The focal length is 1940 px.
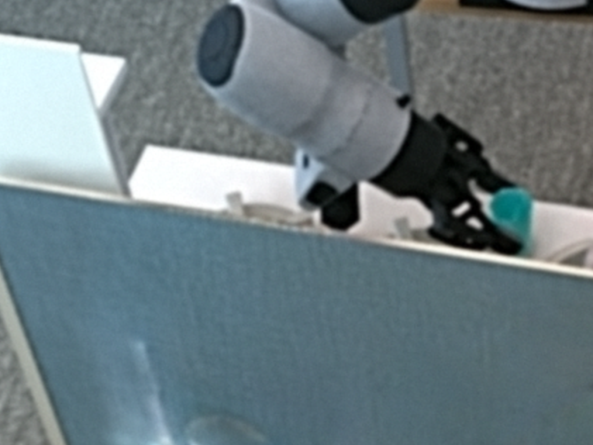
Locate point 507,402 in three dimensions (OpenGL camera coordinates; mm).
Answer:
(165, -141, -1514)

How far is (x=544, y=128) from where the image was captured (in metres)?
2.59

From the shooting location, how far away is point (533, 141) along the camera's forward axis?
2.58 m

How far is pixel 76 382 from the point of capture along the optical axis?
5.538 ft

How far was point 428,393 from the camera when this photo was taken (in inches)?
60.58

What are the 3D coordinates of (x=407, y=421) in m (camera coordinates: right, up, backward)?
(0.090, -0.162, -1.577)

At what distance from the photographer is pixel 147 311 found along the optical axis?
1576mm

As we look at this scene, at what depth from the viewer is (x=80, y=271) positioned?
5.127ft

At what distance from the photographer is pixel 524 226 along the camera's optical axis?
5.741 ft

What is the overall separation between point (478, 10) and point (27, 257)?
0.54m

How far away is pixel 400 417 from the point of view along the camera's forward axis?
5.170 ft

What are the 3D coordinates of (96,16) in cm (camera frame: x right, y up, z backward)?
(-28.7, 29.8, -286.0)

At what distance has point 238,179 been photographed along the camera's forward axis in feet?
6.22

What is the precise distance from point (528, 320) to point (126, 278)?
1.081 ft
